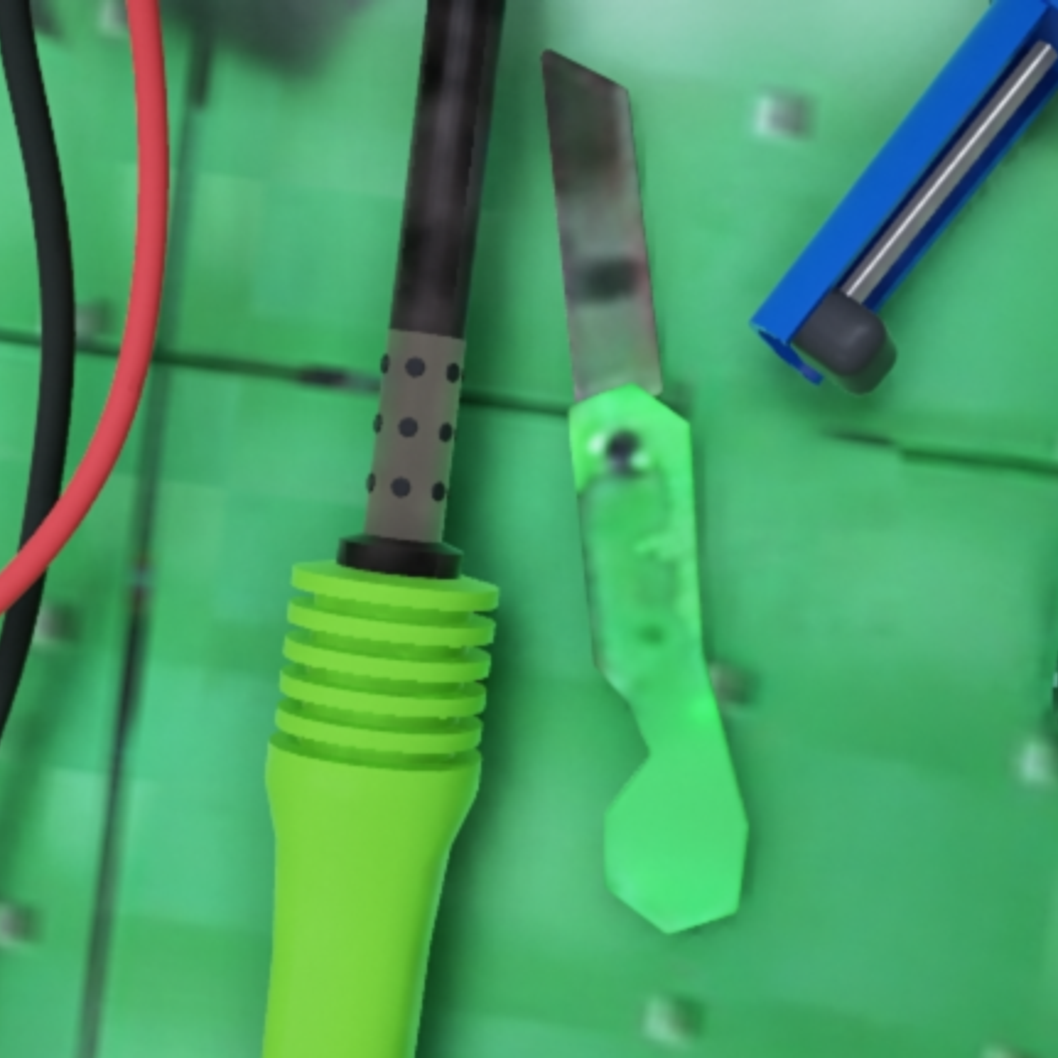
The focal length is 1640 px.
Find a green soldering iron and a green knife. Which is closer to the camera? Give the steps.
Green soldering iron: pixel (398, 634), depth ≈ 19.4 cm
Green knife: pixel (622, 489), depth ≈ 21.4 cm
Comparison: 19.4 < 21.4
Answer: green soldering iron
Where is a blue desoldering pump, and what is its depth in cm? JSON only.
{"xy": [875, 224], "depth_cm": 19.9}
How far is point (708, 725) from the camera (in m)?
0.215
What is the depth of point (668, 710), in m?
0.215
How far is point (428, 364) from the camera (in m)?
0.199
